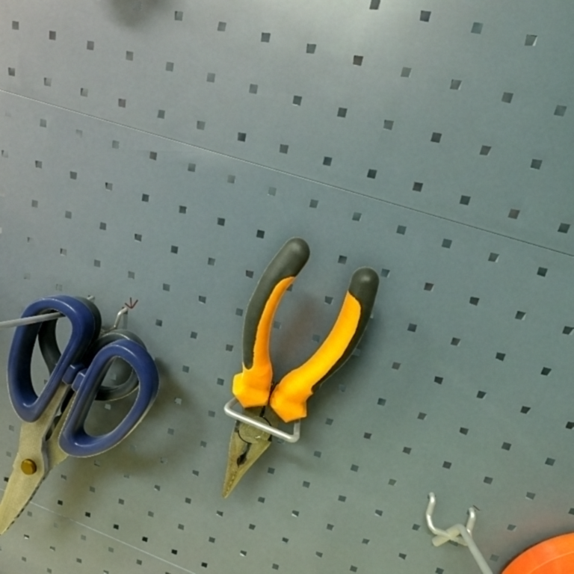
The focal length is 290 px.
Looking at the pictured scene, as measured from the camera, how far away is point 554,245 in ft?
0.468

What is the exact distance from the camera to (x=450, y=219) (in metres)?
0.148

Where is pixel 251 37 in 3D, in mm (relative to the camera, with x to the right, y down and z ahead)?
(-18, -127, 147)

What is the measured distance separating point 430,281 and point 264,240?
0.304ft

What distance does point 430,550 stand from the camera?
0.596ft

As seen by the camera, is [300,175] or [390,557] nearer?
[300,175]

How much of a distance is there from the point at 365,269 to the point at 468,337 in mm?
75

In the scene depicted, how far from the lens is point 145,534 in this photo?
21.5 cm

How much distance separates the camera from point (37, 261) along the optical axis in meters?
0.189

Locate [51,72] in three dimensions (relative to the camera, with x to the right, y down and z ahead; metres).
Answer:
(-0.135, -0.123, 0.166)

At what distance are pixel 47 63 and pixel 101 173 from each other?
0.218 feet

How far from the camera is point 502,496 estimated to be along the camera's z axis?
0.169 m

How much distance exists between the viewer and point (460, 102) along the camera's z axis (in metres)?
0.139

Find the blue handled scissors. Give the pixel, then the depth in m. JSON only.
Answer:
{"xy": [32, 461], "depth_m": 0.171}

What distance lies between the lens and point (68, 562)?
0.232 meters

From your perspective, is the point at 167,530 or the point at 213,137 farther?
the point at 167,530

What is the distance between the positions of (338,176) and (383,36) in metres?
0.066

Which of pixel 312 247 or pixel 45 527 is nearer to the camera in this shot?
pixel 312 247
